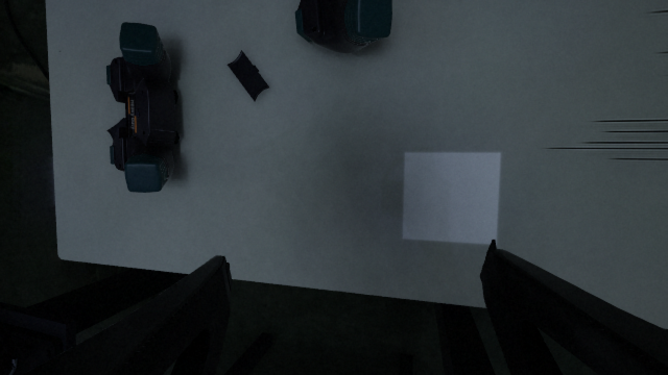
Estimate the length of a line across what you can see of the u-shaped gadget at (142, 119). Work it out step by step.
Actual size ≈ 15.7 cm
Opposite edges: (139, 23), (146, 192)
Size in the image = √((146 − 139)² + (192 − 23)²) = 169 px
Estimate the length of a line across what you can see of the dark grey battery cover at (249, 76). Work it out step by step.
Actual size ≈ 4.5 cm
Opposite edges: (235, 58), (260, 91)
Size in the image = √((260 − 235)² + (91 − 58)²) = 41 px
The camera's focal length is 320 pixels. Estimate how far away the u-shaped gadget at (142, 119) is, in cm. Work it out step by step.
Distance = focal length × actual size ÷ size in the image = 320 × 15.7 ÷ 169 = 29.7 cm
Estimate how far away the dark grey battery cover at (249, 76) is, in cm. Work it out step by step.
Distance = focal length × actual size ÷ size in the image = 320 × 4.5 ÷ 41 = 35.1 cm
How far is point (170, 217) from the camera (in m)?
0.37
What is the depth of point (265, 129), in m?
0.34
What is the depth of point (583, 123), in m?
0.27
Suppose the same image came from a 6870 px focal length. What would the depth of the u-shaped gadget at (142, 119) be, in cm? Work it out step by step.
Distance = focal length × actual size ÷ size in the image = 6870 × 15.7 ÷ 169 = 638.2 cm
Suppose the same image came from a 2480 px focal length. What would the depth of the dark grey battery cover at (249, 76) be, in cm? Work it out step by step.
Distance = focal length × actual size ÷ size in the image = 2480 × 4.5 ÷ 41 = 272.2 cm
